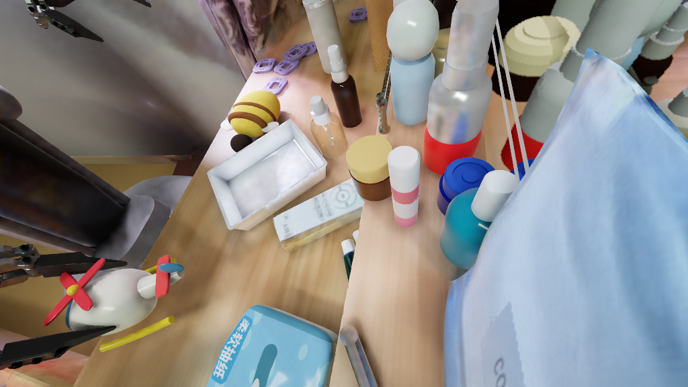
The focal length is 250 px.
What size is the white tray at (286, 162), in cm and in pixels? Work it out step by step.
True span ≈ 14.6 cm
Edge pixels: (219, 206), (313, 145)
Apparent span = √((313 − 219)² + (206 − 145)²) = 112 px
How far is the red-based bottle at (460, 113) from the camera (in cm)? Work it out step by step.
True span ≈ 3.3 cm
Edge pixels: (428, 109), (484, 117)
Apparent span = √((484 − 428)² + (117 − 109)²) = 57 px
Distance = focal length × true span ÷ apparent span = 250 × 3.3 ÷ 57 = 14.5 cm
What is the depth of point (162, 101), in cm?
106.7
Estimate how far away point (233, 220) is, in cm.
31.8
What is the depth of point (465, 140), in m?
0.160
